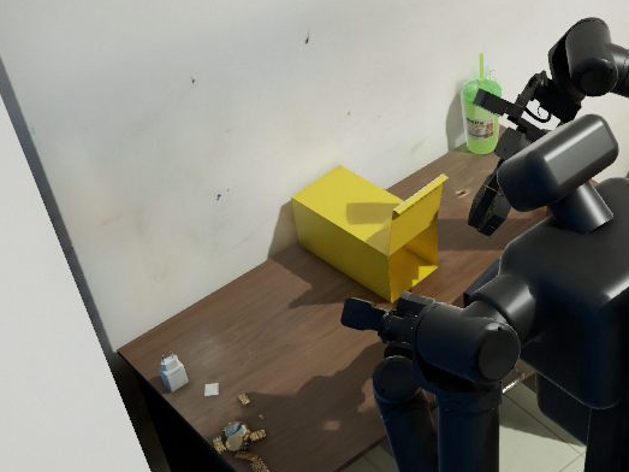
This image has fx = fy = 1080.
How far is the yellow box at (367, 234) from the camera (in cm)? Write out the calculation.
Actual size ≈ 29.2 cm
Edge pixels: (297, 228), (437, 240)
Apparent size = √((437 - 297)² + (240 - 228)²) = 141 px
Depth = focal length · actual size / apparent size = 1080 · 29.2 / 141 = 223.7 cm
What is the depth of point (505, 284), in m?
1.449
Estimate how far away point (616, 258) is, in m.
1.423
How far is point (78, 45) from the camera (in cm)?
167.4
